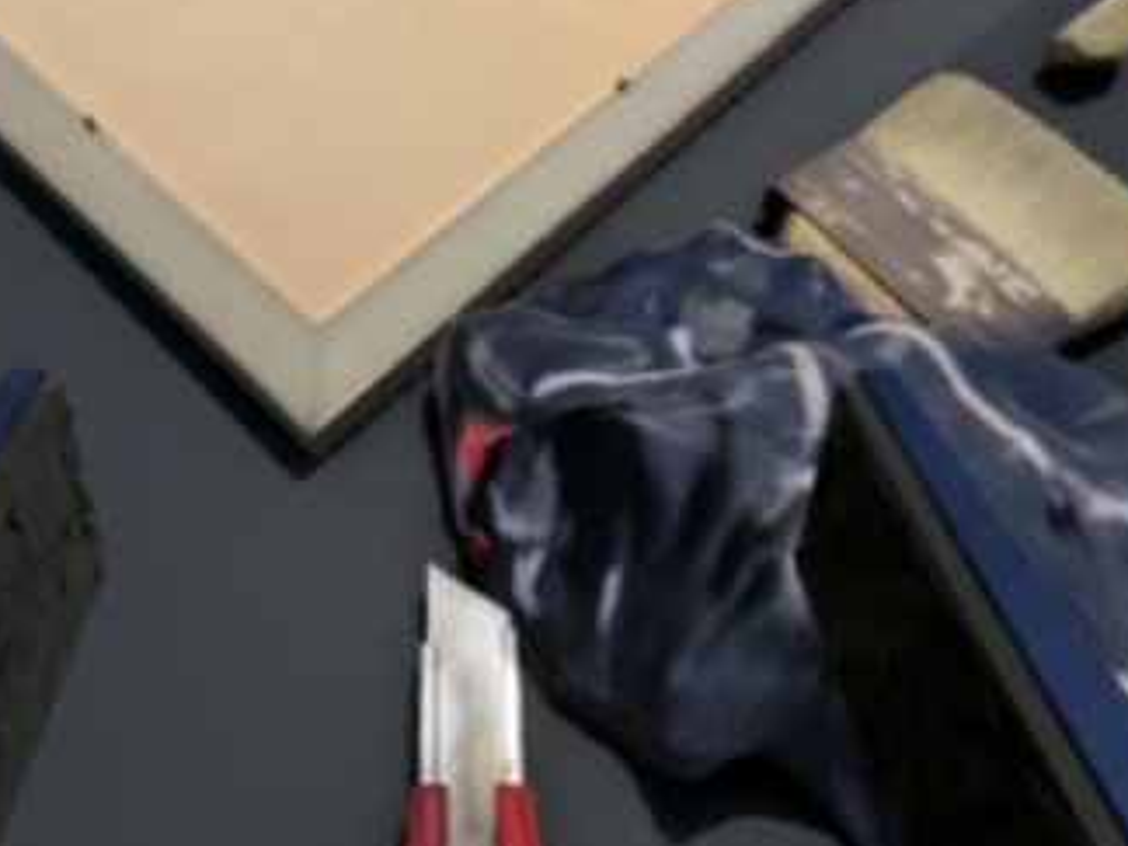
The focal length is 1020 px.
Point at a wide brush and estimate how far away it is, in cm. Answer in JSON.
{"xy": [913, 203], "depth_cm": 26.3}
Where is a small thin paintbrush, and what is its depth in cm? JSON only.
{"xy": [1115, 29], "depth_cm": 29.4}
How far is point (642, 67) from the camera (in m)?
0.295
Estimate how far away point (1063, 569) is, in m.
0.201
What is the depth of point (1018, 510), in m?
0.203
